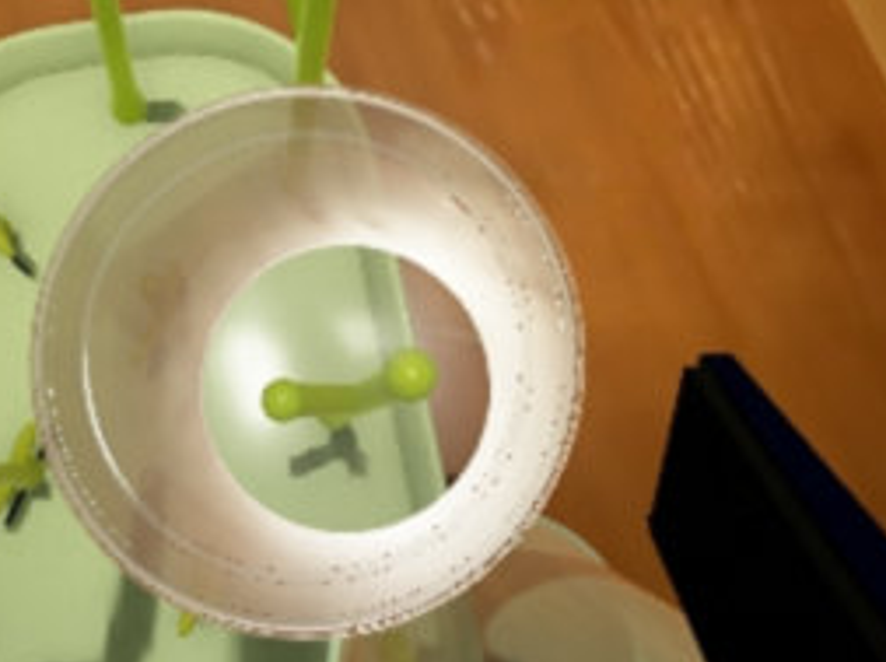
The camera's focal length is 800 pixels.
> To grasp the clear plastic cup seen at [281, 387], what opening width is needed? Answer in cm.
About 6.9 cm.
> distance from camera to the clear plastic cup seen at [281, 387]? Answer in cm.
Somewhere near 10.0 cm.
